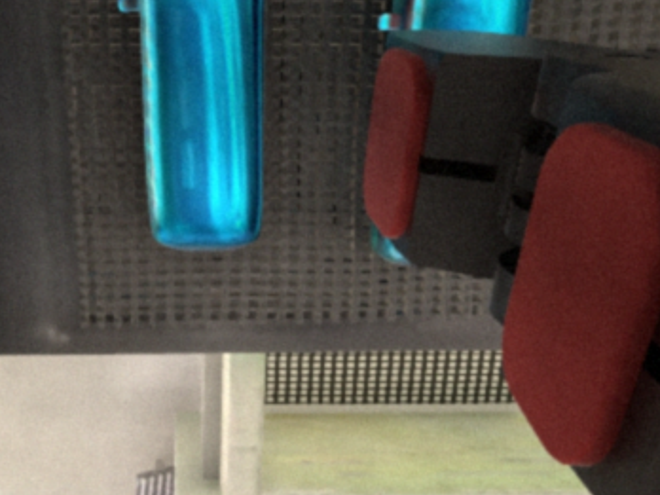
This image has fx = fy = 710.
the surface at (454,279) or the blue clipper at (205,52) nearer to camera
=> The blue clipper at (205,52).
Which sits closer to the camera, the surface at (522,59) or the surface at (169,211), in this frame?
=> The surface at (522,59).
Is the surface at (418,382) in front of the surface at (122,492), as seen from the camera? Reply YES or NO.
=> YES.
Please tell me whether the surface at (236,361) or the surface at (414,124) is farther from the camera.
=> The surface at (236,361).
